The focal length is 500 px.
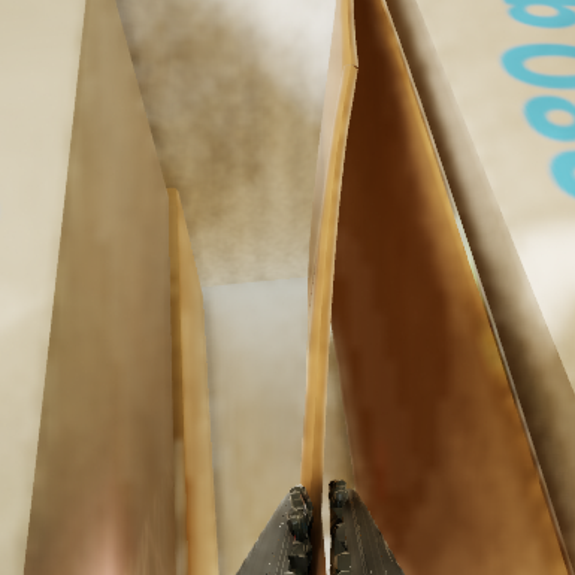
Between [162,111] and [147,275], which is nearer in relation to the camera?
[147,275]

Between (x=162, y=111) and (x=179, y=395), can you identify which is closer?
(x=179, y=395)

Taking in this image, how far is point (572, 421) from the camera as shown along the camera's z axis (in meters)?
0.108

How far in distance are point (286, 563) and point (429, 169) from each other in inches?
4.59

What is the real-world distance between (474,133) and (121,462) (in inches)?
5.59

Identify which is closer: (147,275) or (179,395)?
(147,275)

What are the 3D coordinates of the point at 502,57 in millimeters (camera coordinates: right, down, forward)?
(74, -78, 162)

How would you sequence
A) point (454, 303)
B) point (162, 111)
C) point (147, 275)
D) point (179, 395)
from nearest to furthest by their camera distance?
point (454, 303), point (147, 275), point (179, 395), point (162, 111)

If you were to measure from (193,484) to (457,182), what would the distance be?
197 mm

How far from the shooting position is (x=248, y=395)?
410 millimetres

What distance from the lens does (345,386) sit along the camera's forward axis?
1.238 feet

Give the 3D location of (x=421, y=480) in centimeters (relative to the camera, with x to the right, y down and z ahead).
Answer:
(5.7, 8.0, 20.7)

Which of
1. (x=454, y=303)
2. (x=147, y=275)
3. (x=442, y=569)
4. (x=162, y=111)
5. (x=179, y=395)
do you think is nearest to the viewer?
(x=454, y=303)

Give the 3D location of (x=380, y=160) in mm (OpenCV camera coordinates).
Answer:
(40, -53, 207)

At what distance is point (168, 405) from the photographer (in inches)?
9.52

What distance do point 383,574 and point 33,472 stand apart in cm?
6.8

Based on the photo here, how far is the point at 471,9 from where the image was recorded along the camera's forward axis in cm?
17.5

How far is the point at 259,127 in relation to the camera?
30.0 cm

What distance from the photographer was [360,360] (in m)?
0.318

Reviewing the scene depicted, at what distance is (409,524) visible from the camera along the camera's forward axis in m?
0.233

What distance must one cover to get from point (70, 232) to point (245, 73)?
0.172 m

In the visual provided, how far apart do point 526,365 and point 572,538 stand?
4.1 centimetres

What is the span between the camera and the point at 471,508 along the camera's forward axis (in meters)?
0.155
